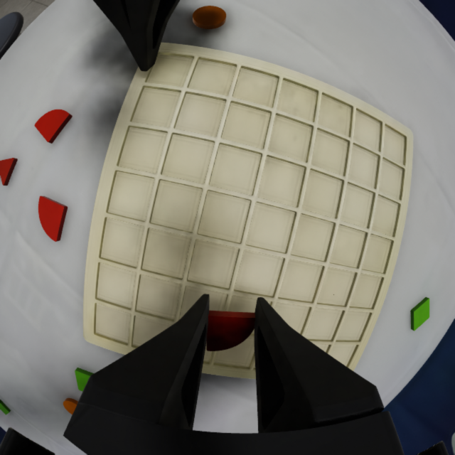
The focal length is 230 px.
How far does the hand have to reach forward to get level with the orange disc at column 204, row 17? 8.5 cm
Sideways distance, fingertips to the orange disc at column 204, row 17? Left: 2.3 cm
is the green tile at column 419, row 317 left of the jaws Nope
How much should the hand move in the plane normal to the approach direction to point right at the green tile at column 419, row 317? Right: 18.2 cm, then down: 6.1 cm
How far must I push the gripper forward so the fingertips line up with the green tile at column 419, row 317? 2.6 cm
